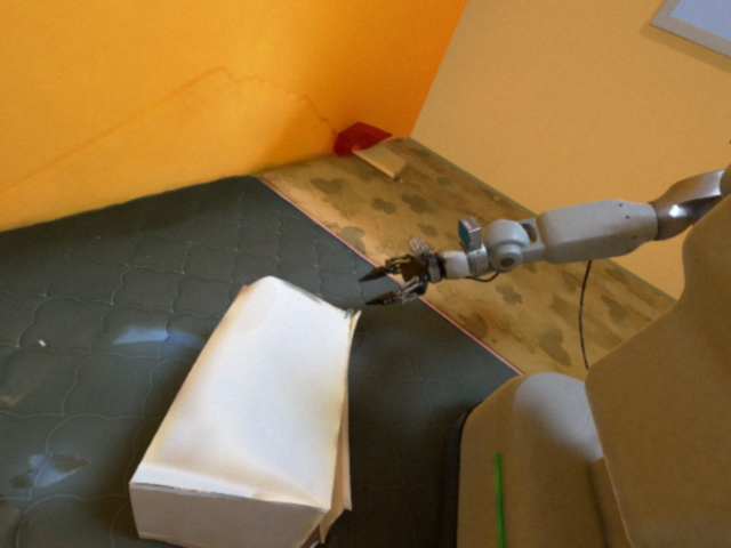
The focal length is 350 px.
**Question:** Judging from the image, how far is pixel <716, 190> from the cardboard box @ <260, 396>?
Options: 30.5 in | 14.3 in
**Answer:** 30.5 in

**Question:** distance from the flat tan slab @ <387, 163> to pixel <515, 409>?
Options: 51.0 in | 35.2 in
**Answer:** 51.0 in

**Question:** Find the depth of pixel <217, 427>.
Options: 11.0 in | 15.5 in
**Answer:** 15.5 in

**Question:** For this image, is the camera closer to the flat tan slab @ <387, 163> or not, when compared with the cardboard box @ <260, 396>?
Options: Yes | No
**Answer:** No

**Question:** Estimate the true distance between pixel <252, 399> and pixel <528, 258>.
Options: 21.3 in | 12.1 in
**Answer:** 21.3 in

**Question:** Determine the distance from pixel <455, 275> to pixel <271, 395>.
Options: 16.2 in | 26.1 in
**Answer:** 16.2 in

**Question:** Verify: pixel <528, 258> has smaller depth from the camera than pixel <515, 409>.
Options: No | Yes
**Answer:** No

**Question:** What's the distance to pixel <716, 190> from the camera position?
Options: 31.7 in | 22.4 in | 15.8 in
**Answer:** 22.4 in

